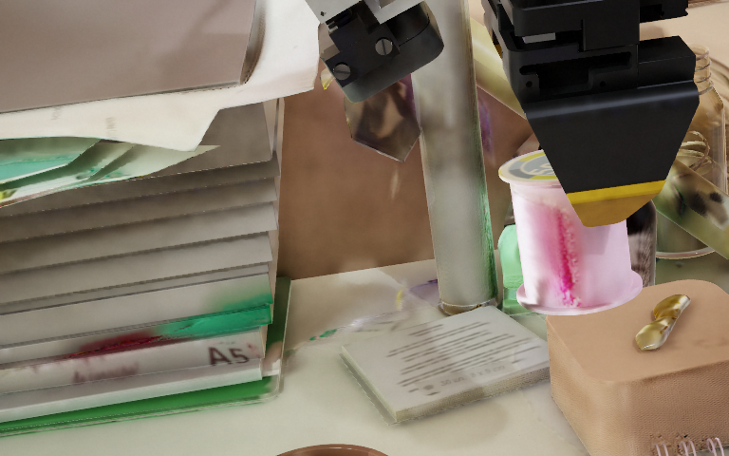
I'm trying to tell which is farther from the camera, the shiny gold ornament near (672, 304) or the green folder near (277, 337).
green folder
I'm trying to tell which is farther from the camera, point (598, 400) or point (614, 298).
point (598, 400)
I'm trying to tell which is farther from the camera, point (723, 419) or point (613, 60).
point (723, 419)
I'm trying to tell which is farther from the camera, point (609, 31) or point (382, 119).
point (382, 119)
